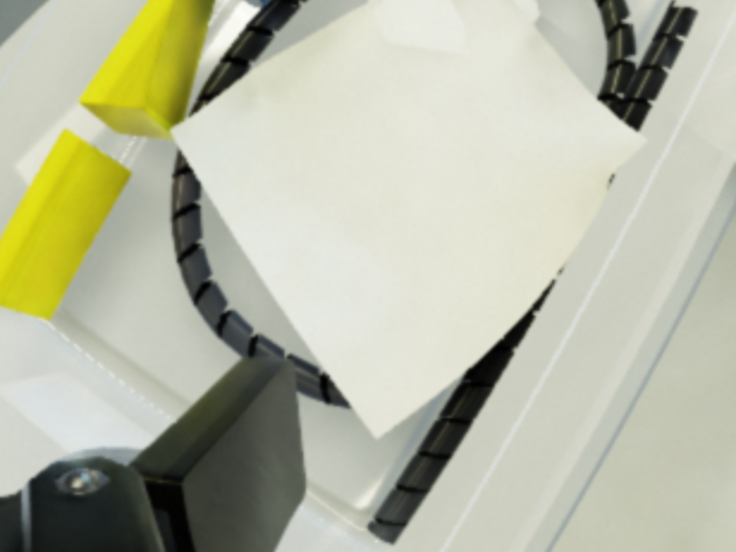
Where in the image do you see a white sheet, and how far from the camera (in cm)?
(483, 173), 25.9 cm

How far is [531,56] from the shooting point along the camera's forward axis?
0.872 ft

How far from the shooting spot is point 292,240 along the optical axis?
26.9 cm

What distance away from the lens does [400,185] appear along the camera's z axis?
26.9cm

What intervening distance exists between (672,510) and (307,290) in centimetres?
14.0

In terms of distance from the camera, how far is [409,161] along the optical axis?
270 millimetres

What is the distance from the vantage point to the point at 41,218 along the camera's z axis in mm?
252

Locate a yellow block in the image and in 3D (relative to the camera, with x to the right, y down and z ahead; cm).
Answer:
[151, 58], at (-7.1, -6.7, 25.4)

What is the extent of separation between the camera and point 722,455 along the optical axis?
0.257 meters

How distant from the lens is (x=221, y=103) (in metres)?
0.270

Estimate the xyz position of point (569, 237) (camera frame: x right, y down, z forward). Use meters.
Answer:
(0.058, -0.011, 0.231)

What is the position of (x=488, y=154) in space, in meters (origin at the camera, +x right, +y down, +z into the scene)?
(0.039, -0.039, 0.261)

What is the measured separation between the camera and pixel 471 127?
0.266 meters
